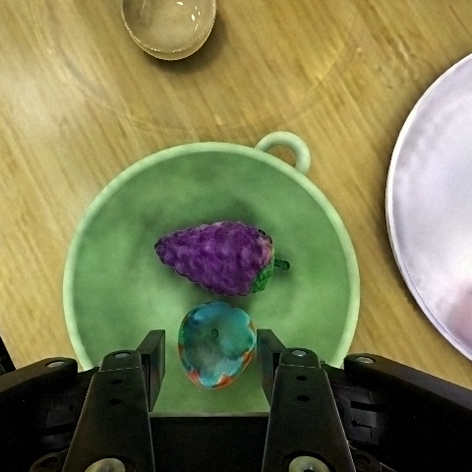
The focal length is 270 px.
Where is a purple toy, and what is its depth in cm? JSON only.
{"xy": [220, 252], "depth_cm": 15.1}
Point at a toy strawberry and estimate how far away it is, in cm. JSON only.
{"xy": [205, 342], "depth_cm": 14.0}
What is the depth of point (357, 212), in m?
0.20
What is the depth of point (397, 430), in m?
0.08
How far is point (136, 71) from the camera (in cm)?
20.5
